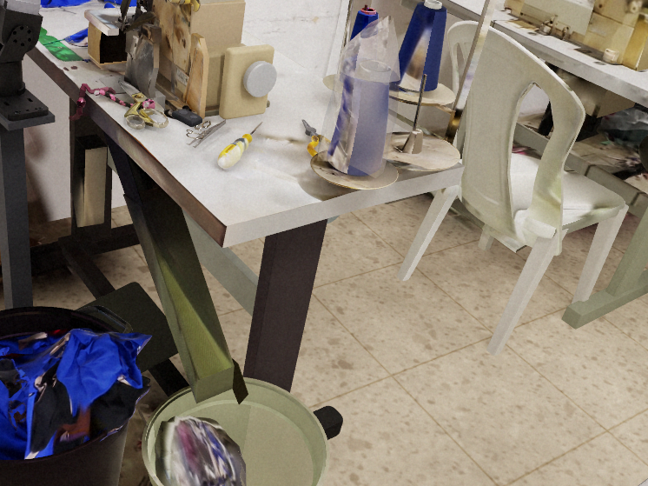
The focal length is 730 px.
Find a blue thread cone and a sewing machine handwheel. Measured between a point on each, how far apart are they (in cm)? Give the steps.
Blue thread cone: at (376, 87), depth: about 100.8 cm
Sewing machine handwheel: at (254, 80), depth: about 126.1 cm
Difference in the image plane: about 18.6 cm
Depth difference = 126.1 - 100.8 = 25.3 cm
Straight-line distance = sqrt(difference in the image plane^2 + depth difference^2) = sqrt(18.6^2 + 25.3^2) = 31.4 cm
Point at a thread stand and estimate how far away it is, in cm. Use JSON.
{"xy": [433, 157], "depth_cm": 119.3}
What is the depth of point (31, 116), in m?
1.190
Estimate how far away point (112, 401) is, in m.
1.171
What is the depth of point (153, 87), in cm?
132.3
